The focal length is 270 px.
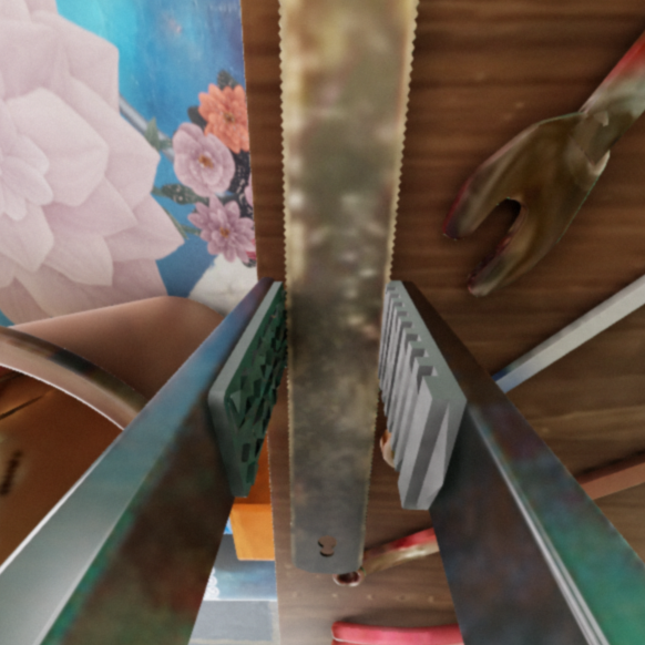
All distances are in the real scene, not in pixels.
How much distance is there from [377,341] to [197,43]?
0.237 meters

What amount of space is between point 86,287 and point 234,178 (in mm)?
163

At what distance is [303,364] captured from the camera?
7.1cm

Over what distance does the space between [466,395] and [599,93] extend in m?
0.094

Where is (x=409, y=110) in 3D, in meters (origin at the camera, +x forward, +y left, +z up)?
(0.075, -0.026, 0.062)

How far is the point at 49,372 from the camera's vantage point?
99mm

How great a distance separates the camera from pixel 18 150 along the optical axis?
20.4 cm

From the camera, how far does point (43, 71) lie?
0.184 meters

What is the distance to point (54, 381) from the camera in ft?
0.328

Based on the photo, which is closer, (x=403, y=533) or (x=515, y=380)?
(x=515, y=380)

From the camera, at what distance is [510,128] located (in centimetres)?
7.5

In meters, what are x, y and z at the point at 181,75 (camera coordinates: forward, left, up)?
(0.180, 0.095, 0.169)

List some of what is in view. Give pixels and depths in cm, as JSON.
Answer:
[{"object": "saw blade", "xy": [358, 2], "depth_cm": 4.5}, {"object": "pliers", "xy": [421, 642], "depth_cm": 14.6}, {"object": "open spanner", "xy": [566, 159], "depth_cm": 6.9}]

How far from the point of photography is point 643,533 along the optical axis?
0.130 meters

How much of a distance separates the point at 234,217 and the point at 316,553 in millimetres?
213

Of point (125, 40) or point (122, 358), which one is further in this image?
point (125, 40)

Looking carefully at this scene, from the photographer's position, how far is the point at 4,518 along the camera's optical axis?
173 mm
